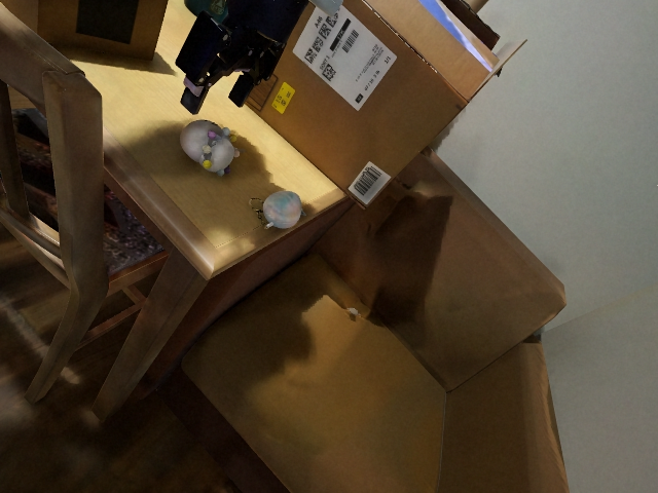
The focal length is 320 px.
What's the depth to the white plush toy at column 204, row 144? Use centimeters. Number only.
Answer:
41.4
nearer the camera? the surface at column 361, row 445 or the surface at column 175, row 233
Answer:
surface at column 175, row 233
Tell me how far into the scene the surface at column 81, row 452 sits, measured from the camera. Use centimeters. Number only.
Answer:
76.9
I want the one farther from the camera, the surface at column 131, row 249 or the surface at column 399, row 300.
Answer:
surface at column 399, row 300
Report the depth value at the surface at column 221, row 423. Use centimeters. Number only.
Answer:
76.8
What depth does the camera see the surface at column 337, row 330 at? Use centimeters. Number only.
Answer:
83.9
